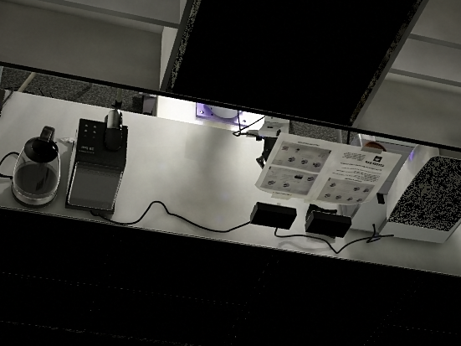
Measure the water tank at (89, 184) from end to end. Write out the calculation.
Real size ≈ 15.9 cm
Edge pixels: (72, 182), (117, 189)
Size in the image = √((117 - 72)² + (189 - 182)²) = 46 px
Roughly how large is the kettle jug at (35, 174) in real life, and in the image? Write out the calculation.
Real size ≈ 27.5 cm
Edge pixels: (31, 204), (44, 126)
Size in the image = √((44 - 31)² + (204 - 126)²) = 79 px
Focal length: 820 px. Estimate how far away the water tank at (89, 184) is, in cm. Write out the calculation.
Depth = focal length × real size / size in the image = 820 × 15.9 / 46 = 283.4 cm
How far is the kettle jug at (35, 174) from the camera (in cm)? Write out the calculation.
Depth = focal length × real size / size in the image = 820 × 27.5 / 79 = 285.4 cm
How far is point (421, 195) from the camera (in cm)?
285.0
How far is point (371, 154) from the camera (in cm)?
269.0
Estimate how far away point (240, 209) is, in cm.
314.5
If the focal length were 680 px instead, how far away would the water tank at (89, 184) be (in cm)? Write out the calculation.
Depth = focal length × real size / size in the image = 680 × 15.9 / 46 = 235.0 cm
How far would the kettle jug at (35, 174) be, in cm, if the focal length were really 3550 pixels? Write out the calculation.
Depth = focal length × real size / size in the image = 3550 × 27.5 / 79 = 1235.8 cm
